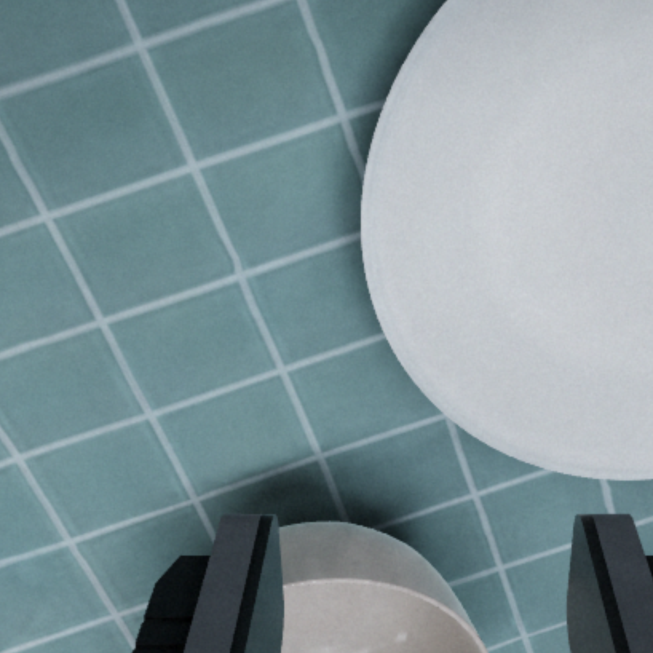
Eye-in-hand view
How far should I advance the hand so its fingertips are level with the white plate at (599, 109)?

approximately 19.7 cm

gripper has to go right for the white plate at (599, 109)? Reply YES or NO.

YES

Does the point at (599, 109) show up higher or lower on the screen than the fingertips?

higher

